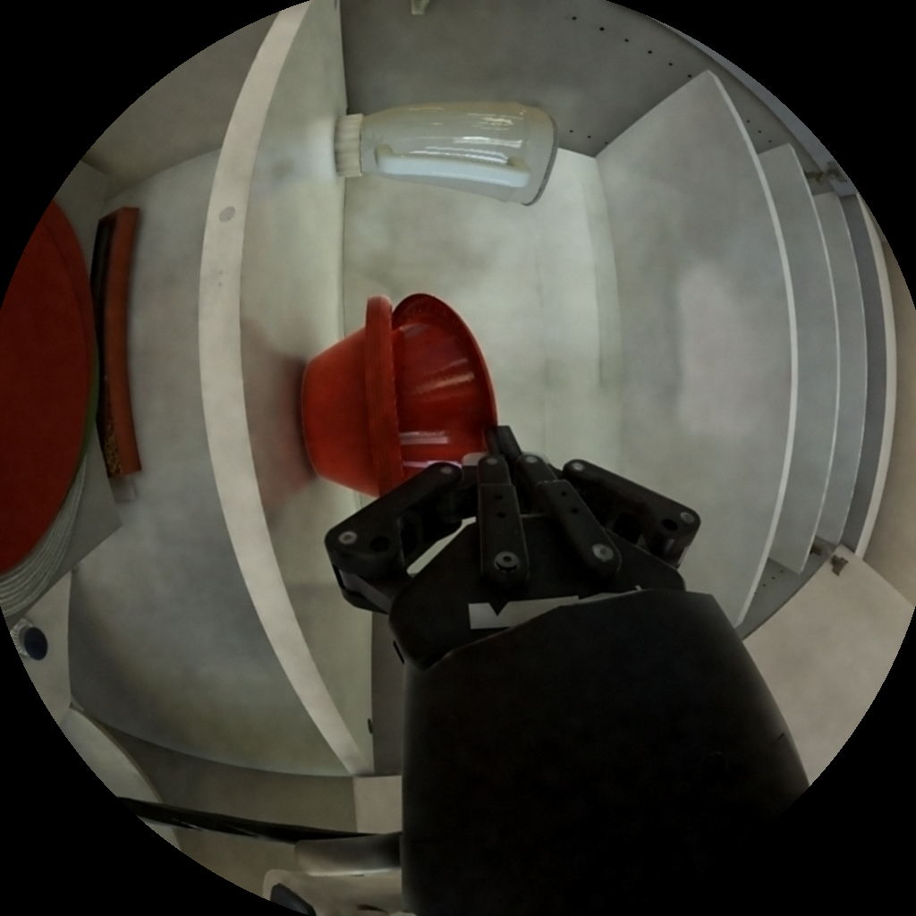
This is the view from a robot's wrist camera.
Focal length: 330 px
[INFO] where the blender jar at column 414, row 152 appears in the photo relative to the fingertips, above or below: above
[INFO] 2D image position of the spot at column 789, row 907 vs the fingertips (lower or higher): lower
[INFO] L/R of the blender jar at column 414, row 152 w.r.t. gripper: left
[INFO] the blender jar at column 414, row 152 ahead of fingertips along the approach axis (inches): 7
